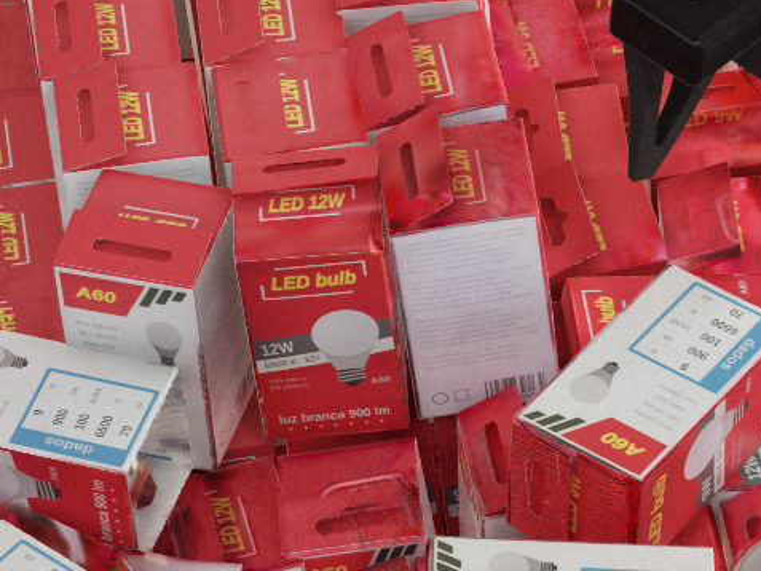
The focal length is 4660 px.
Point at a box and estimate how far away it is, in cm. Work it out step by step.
Location: (437, 254)
Edges: (449, 127), (488, 396)
Span in the image = √((488 - 449)² + (396 - 127)²) = 272 px
Actual span ≈ 11.2 cm
Distance = focal length · actual span / span in the image = 4660 · 11.2 / 272 = 191.9 cm
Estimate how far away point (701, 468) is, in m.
1.808
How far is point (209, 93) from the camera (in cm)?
189.4
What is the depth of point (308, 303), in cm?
182.1
